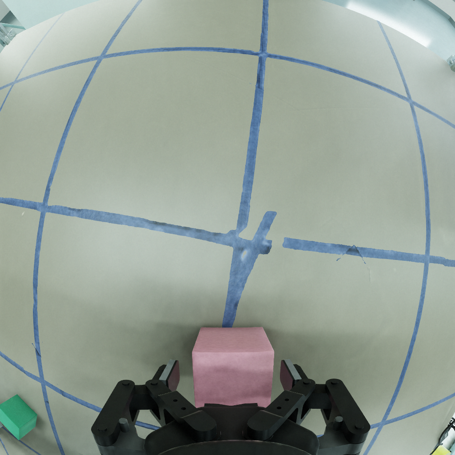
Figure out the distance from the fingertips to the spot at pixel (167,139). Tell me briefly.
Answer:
The gap is 22.8 centimetres.
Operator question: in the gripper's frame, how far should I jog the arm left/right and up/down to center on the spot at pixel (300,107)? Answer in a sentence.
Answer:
Move the gripper 8.1 centimetres to the right and 26.2 centimetres up.
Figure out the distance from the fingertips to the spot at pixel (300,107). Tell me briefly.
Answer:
The gap is 27.5 centimetres.
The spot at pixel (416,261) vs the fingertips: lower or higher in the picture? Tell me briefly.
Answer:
In the picture, the spot at pixel (416,261) appears higher than the fingertips.
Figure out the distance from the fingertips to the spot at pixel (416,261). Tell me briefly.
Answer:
The gap is 24.3 centimetres.
